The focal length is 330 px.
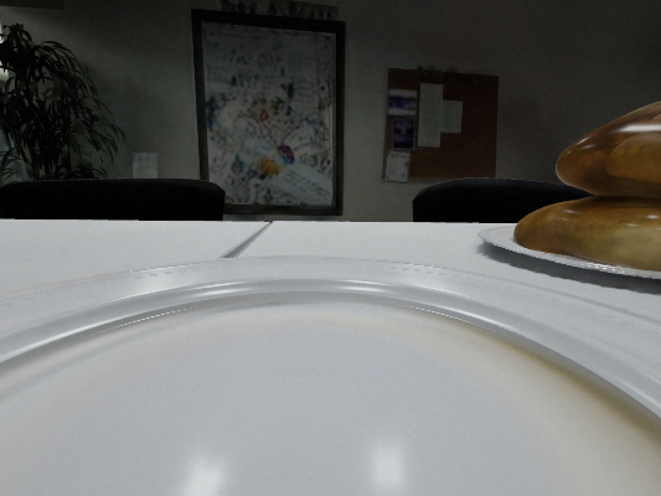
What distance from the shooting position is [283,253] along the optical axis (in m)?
0.220

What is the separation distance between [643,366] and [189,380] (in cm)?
9.4

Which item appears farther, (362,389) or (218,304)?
(218,304)

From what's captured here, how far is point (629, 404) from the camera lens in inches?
2.42

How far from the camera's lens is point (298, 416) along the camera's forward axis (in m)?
0.060

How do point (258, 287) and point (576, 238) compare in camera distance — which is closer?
point (258, 287)

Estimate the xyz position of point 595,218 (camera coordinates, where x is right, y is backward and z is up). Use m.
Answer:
(0.152, -0.183, 0.016)

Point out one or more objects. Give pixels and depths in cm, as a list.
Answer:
- white plate (504, 233): 26.1 cm

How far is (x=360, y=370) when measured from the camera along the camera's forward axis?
75mm

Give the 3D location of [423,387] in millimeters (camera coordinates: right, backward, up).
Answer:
(20, -68, -29)

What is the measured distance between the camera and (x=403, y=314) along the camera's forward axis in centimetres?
10.9

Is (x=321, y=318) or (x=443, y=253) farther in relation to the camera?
(x=443, y=253)

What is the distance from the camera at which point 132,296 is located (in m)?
0.107

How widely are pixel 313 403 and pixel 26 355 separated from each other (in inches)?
2.75

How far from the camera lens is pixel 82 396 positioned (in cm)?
6.6

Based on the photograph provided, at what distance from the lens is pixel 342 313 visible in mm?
110

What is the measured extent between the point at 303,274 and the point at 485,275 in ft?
0.229

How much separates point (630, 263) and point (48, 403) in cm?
23.9
